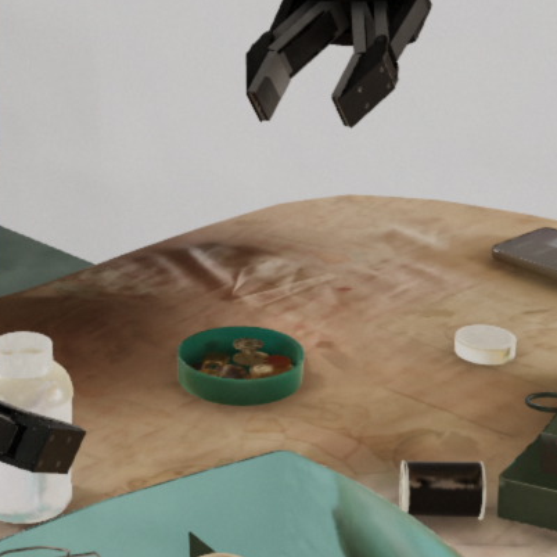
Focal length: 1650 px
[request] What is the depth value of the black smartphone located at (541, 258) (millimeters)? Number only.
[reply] 1300
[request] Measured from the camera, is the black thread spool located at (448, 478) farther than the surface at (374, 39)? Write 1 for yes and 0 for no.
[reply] 0
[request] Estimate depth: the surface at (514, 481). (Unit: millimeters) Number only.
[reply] 925
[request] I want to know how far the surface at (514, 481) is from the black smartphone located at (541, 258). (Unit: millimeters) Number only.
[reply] 403
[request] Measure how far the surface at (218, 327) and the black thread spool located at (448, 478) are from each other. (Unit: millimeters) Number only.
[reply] 261
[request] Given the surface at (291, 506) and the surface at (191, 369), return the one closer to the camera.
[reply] surface at (291, 506)
